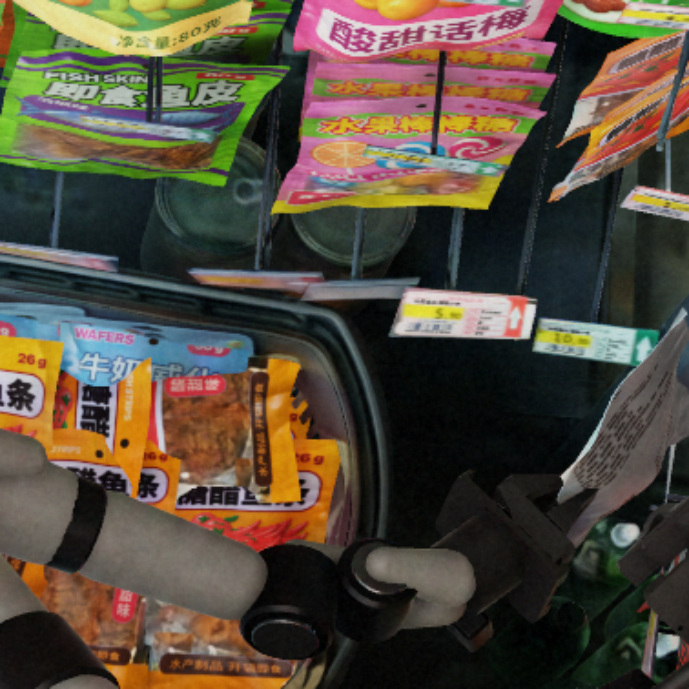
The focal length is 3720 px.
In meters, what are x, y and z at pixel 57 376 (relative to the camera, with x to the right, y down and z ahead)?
(-0.234, 0.026, 3.023)

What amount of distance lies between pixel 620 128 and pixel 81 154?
0.413 m

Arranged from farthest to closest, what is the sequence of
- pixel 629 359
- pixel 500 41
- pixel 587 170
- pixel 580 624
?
1. pixel 580 624
2. pixel 629 359
3. pixel 587 170
4. pixel 500 41

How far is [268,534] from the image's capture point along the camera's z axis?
2.968 m

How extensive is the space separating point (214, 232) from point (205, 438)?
176 millimetres

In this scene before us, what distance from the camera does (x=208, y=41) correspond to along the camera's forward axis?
265.3 cm

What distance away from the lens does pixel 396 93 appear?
265.0 centimetres

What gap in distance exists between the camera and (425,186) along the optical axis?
109.29 inches

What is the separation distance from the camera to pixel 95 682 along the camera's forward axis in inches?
88.04

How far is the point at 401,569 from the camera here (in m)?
2.535

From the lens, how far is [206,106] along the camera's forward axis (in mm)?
2667

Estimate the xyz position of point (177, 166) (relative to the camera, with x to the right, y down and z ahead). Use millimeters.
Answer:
(-126, -134, 2795)

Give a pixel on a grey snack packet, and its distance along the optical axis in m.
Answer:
(626, 440), 2.652 m

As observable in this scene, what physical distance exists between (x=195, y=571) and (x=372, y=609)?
0.128 meters

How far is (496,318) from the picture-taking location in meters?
2.882

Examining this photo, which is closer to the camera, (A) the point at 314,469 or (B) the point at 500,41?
(B) the point at 500,41

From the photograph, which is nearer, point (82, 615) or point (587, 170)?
point (587, 170)

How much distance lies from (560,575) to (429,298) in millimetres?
360
